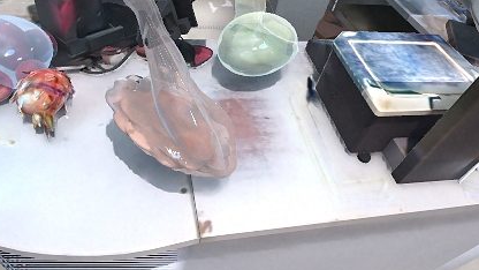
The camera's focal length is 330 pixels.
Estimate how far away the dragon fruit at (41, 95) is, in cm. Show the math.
Physical size ≈ 11.5 cm
Endpoints: (29, 116), (58, 70)
Size in pixels = sqrt((58 - 29)^2 + (116 - 70)^2) = 54 px
Distance from the camera = focal length * physical size / size in pixels = 330 * 11.5 / 54 = 70.3 cm
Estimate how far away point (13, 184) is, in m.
0.607
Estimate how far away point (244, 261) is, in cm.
80.5
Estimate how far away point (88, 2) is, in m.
0.807
